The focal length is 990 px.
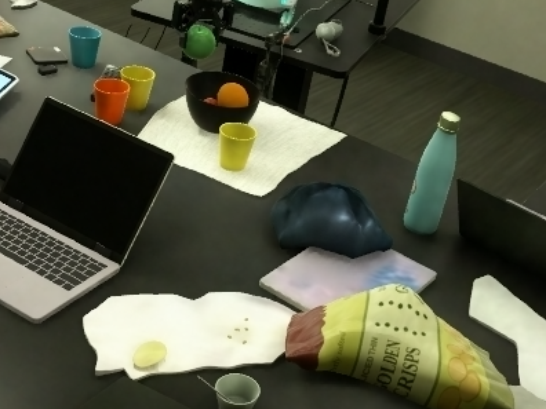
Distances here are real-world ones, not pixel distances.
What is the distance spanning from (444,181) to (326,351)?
550mm

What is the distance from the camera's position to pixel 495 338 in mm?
1737

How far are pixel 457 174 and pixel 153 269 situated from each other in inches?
91.18

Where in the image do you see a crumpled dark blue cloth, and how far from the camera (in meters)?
[334, 210], 1.833 meters

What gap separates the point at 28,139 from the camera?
6.004ft

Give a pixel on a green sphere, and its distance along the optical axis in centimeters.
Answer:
(200, 48), 216.1 centimeters

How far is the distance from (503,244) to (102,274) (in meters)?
0.773

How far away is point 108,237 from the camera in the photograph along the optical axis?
5.677ft

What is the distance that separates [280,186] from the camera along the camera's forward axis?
206.4 cm

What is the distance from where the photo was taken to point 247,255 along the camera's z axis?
5.990 feet

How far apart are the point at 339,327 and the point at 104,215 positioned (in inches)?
19.07

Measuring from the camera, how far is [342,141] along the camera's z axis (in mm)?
2291

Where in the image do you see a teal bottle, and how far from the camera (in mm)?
[422, 212], 1959 mm

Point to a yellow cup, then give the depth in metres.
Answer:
[229, 145], 2.040 metres

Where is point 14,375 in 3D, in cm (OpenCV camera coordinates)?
(-38.3, 25.4, 145.2)

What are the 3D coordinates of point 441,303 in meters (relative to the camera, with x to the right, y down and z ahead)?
(0.303, 0.179, 1.798)

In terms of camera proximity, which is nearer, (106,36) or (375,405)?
(375,405)

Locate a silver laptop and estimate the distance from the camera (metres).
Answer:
[46,203], 1.792 metres

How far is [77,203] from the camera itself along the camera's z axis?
1766 mm

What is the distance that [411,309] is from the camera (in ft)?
5.107

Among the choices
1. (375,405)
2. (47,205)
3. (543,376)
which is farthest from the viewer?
(47,205)

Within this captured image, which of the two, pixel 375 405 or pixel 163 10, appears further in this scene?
pixel 163 10
